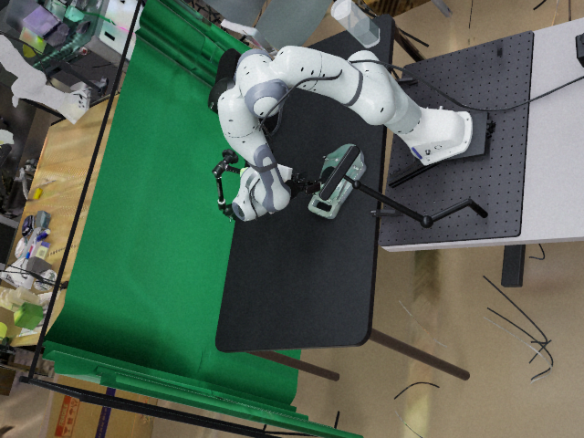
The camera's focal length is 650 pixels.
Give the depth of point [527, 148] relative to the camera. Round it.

Roughly 191 centimeters.

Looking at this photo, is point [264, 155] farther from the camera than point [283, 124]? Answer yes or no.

no

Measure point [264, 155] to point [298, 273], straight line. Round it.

~58 centimeters

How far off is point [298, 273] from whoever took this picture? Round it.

Its depth is about 232 centimeters.

